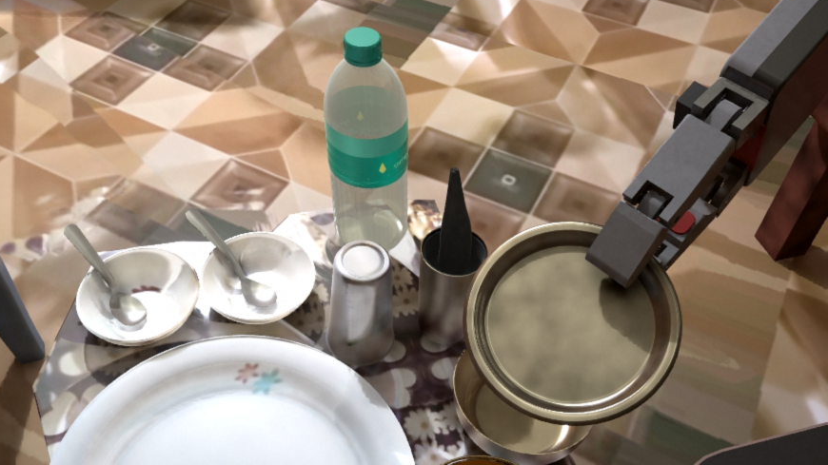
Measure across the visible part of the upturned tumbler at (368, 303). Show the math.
Actual span: about 5.5 cm
Edges: (330, 303), (391, 303)
Span in the image = 391 - 330 = 61 px
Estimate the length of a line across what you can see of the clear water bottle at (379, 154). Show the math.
Actual span: about 7.7 cm
Edges: (327, 154), (408, 154)
Span in the image = 408 - 327 = 81 px
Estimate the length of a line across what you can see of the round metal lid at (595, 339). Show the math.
Actual span: about 14.9 cm
Edges: (478, 269), (664, 381)
Span in the image = sqrt((664 - 478)^2 + (381 - 269)^2) = 217 px
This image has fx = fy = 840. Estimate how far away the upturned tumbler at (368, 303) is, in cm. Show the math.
Depth = focal length * actual span / span in the image = 840 * 5.5 / 61 = 75.7 cm
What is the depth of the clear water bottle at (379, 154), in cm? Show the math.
Depth = focal length * actual span / span in the image = 840 * 7.7 / 81 = 79.9 cm
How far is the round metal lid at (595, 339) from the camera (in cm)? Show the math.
Depth = focal length * actual span / span in the image = 840 * 14.9 / 217 = 57.7 cm
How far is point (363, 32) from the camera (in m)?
0.738
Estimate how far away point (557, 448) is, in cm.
72.4
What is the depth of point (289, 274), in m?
0.852
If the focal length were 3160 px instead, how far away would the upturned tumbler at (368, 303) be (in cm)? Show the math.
Depth = focal length * actual span / span in the image = 3160 * 5.5 / 61 = 284.9 cm
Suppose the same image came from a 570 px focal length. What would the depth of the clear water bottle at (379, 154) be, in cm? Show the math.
Depth = focal length * actual span / span in the image = 570 * 7.7 / 81 = 54.2 cm
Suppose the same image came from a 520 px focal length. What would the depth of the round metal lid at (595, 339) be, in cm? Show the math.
Depth = focal length * actual span / span in the image = 520 * 14.9 / 217 = 35.7 cm
